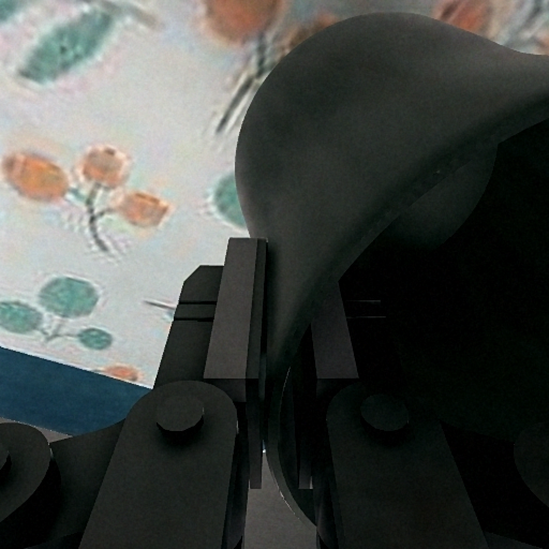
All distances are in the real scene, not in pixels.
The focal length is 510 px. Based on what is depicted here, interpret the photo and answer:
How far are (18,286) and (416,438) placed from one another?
279 mm

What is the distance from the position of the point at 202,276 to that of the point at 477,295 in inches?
3.61

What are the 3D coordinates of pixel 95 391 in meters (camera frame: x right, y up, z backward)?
(-0.129, -0.085, -0.368)

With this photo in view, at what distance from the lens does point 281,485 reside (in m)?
0.073

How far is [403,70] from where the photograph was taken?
8.8cm

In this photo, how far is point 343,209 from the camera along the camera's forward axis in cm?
6.1

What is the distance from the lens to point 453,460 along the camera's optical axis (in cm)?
5.0

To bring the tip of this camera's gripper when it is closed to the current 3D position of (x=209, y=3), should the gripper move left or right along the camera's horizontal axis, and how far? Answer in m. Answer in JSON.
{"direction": "left", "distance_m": 0.024}

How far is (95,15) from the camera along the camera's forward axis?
0.184m

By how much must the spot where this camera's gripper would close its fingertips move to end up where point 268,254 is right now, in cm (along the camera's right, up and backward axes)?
(-0.2, 0.9, -0.3)

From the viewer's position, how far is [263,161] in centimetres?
11.2

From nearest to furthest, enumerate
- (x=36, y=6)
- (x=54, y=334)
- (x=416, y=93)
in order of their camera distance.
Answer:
(x=416, y=93), (x=36, y=6), (x=54, y=334)

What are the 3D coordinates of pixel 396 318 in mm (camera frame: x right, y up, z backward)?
(36, -13, -151)

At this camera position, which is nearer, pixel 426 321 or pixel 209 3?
pixel 426 321

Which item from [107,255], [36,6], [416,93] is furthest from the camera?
[107,255]

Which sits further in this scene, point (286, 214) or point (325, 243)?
point (286, 214)

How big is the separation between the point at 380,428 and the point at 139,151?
19.9cm

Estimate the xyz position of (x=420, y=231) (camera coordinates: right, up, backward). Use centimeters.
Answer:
(4.7, 1.4, -16.5)

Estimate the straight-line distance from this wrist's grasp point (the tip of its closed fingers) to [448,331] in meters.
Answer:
0.069

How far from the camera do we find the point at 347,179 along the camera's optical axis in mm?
66

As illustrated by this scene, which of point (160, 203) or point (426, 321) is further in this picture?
point (160, 203)

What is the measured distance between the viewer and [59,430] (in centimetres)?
40.7

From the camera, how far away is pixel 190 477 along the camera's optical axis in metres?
0.049

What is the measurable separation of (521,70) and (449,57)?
0.025 metres

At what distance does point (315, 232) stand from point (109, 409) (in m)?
0.362

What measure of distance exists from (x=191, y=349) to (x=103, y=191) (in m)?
0.188

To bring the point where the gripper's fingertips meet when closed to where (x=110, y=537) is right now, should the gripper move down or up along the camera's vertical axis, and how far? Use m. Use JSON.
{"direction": "down", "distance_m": 0.018}
